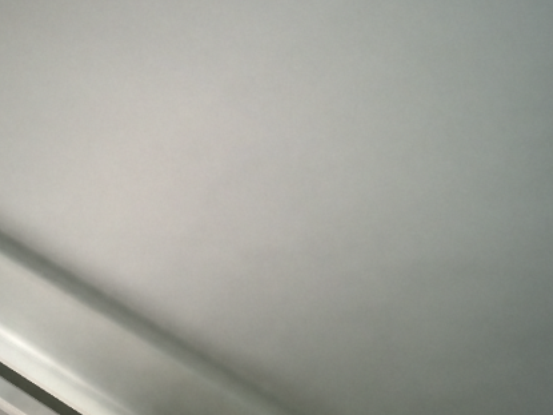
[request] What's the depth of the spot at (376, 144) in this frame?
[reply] 19.5 centimetres
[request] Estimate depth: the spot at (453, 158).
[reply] 19.5 centimetres
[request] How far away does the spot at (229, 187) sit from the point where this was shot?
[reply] 18.8 centimetres
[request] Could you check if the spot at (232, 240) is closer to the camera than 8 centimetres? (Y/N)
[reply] N
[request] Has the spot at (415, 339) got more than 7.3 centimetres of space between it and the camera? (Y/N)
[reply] Y
